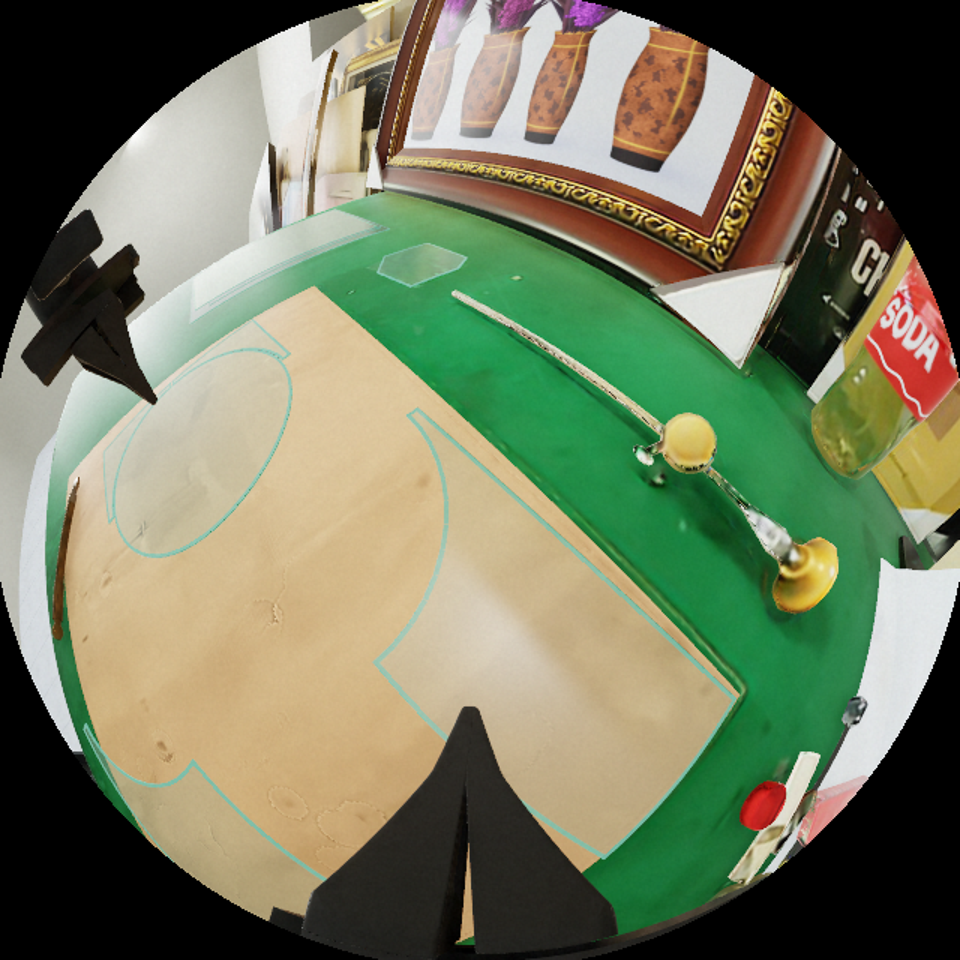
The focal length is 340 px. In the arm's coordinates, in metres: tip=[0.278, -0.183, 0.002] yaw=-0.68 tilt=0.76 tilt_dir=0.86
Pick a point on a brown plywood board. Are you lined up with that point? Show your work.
Brown plywood board: pixel (287, 678)
Spot straight below the gripper: (470, 704)
Gap right in the picture ~ -0.082 m
Gap up in the picture ~ 0.002 m
Picture right, in the arm's axes = (cos(yaw), sin(yaw)) = (cos(-0.68), sin(-0.68)) = (0.778, -0.629)
Picture up, in the arm's axes = (-sin(yaw), cos(yaw)) = (0.629, 0.778)
Move = gap right * picture right + gap up * picture up = -0.082 * (0.778, -0.629) + 0.002 * (0.629, 0.778) = (-0.063, 0.053) m
Goal = tip + move = (0.278, -0.183) + (-0.063, 0.053) = (0.215, -0.130) m
Length of the move = sqrt((-0.063)**2 + 0.053**2) = 0.082 m
Lined up (within 0.02 m)? 0.082 >= 0.02, so no
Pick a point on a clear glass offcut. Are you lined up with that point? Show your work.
Clear glass offcut: pixel (111, 456)
Spot straight below the gripper: (470, 704)
Gap right in the picture ~ -0.320 m
Gap up in the picture ~ 0.123 m
Picture right, in the arm's axes = (cos(yaw), sin(yaw)) = (cos(-0.68), sin(-0.68)) = (0.778, -0.629)
Picture up, in the arm's axes = (-sin(yaw), cos(yaw)) = (0.629, 0.778)
Move = gap right * picture right + gap up * picture up = -0.320 * (0.778, -0.629) + 0.123 * (0.629, 0.778) = (-0.172, 0.297) m
Goal = tip + move = (0.278, -0.183) + (-0.172, 0.297) = (0.106, 0.114) m
Length of the move = sqrt((-0.172)**2 + 0.297**2) = 0.343 m
Lined up (within 0.02 m)? 0.343 >= 0.02, so no
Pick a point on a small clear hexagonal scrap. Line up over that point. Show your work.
Small clear hexagonal scrap: pixel (399, 264)
Spot straight below the gripper: (470, 704)
Gap right in the picture ~ -0.079 m
Gap up in the picture ~ 0.363 m
Picture right, in the arm's axes = (cos(yaw), sin(yaw)) = (cos(-0.68), sin(-0.68)) = (0.778, -0.629)
Picture up, in the arm's axes = (-sin(yaw), cos(yaw)) = (0.629, 0.778)
Move = gap right * picture right + gap up * picture up = -0.079 * (0.778, -0.629) + 0.363 * (0.629, 0.778) = (0.167, 0.332) m
Goal = tip + move = (0.278, -0.183) + (0.167, 0.332) = (0.445, 0.149) m
Length of the move = sqrt(0.167**2 + 0.332**2) = 0.372 m
Lined up before moving (within 0.02 m)? 0.372 >= 0.02, so no
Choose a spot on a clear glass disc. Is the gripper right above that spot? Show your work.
Clear glass disc: pixel (201, 455)
Spot straight below the gripper: (470, 704)
Gap right in the picture ~ -0.179 m
Gap up in the picture ~ 0.120 m
Picture right, in the arm's axes = (cos(yaw), sin(yaw)) = (cos(-0.68), sin(-0.68)) = (0.778, -0.629)
Picture up, in the arm's axes = (-sin(yaw), cos(yaw)) = (0.629, 0.778)
Move = gap right * picture right + gap up * picture up = -0.179 * (0.778, -0.629) + 0.120 * (0.629, 0.778) = (-0.064, 0.206) m
Goal = tip + move = (0.278, -0.183) + (-0.064, 0.206) = (0.214, 0.023) m
Length of the move = sqrt((-0.064)**2 + 0.206**2) = 0.216 m
Lined up (within 0.02 m)? 0.216 >= 0.02, so no
